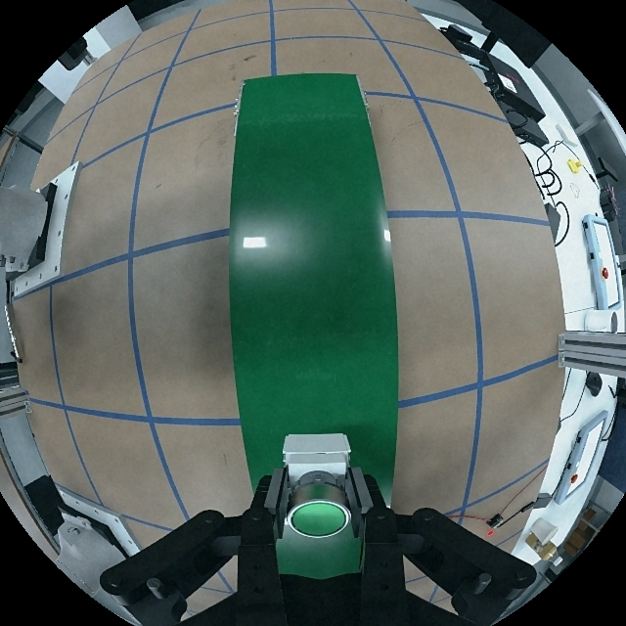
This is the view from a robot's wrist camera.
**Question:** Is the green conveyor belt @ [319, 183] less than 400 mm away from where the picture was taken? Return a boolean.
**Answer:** True

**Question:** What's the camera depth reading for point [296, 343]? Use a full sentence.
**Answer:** In camera coordinates, point [296, 343] has a depth of 220 mm.

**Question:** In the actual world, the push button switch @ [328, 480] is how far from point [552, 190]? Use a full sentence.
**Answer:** The estimated distance from point [552, 190] to the push button switch @ [328, 480] is 795 mm.

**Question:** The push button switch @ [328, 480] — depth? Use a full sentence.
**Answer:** The depth at the push button switch @ [328, 480] is 98 mm.

